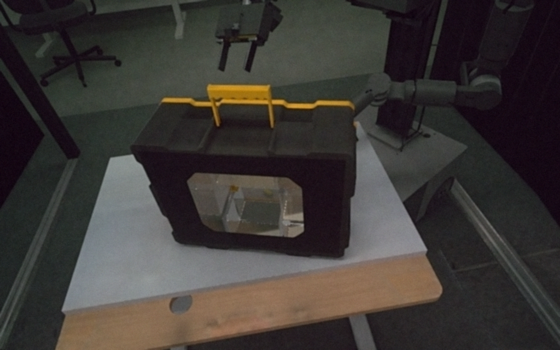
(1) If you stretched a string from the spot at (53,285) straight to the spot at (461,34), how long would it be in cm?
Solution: 245.4 cm
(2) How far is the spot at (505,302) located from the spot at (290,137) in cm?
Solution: 121.6 cm
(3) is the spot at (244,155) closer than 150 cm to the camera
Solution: yes
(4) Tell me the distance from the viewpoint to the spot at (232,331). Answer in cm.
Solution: 70.0 cm
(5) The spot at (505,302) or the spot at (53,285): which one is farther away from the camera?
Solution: the spot at (53,285)
